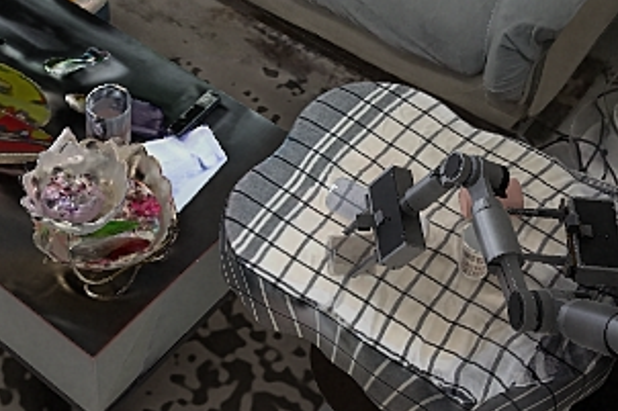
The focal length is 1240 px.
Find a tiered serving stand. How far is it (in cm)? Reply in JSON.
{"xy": [95, 193], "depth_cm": 219.4}
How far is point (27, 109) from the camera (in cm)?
265.8
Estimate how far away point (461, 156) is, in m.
2.03
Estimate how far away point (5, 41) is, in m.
2.83
